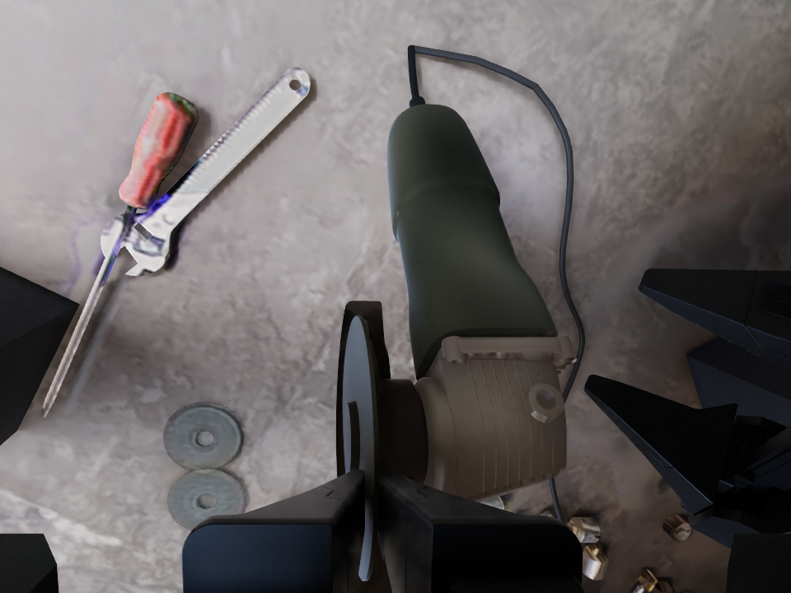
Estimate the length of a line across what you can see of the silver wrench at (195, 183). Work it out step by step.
Physical size: about 20.7 cm
Endpoints: (134, 257), (294, 67)
Apparent size = sqrt((294 - 134)^2 + (257 - 67)^2) = 248 px
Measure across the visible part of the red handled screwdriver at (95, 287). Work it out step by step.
Physical size: about 28.6 cm
Endpoints: (44, 400), (182, 97)
Apparent size = sqrt((182 - 44)^2 + (400 - 97)^2) = 333 px
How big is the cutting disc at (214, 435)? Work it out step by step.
Physical size: about 7.9 cm
Endpoints: (163, 438), (246, 434)
Apparent size = sqrt((246 - 163)^2 + (438 - 434)^2) = 83 px
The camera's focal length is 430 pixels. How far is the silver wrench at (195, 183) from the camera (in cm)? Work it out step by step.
Depth = focal length * physical size / apparent size = 430 * 20.7 / 248 = 35.9 cm
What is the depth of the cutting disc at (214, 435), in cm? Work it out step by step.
Depth = focal length * physical size / apparent size = 430 * 7.9 / 83 = 40.9 cm
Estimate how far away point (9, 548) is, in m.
0.074
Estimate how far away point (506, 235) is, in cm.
23.2
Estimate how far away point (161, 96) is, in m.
0.329
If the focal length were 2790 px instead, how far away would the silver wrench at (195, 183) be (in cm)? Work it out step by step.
Depth = focal length * physical size / apparent size = 2790 * 20.7 / 248 = 232.9 cm
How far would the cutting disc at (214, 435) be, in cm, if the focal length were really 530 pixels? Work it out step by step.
Depth = focal length * physical size / apparent size = 530 * 7.9 / 83 = 50.4 cm
